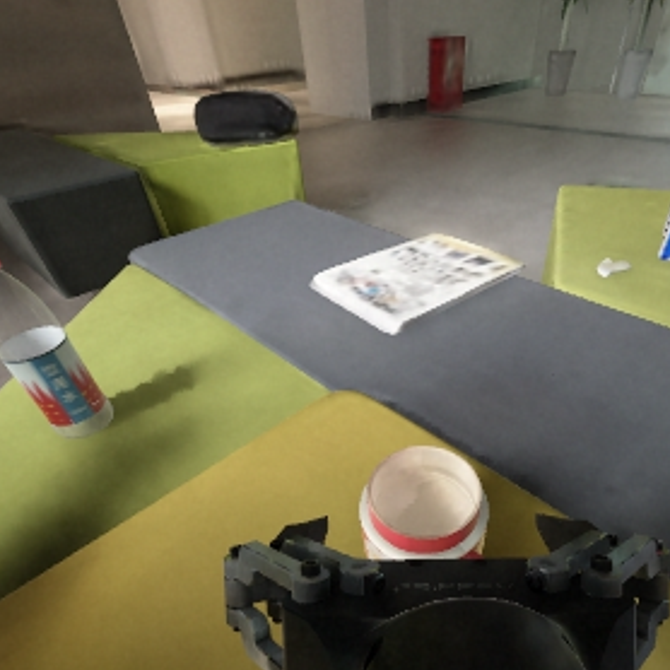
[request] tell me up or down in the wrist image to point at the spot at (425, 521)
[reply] down
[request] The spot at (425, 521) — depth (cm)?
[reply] about 37.7 cm
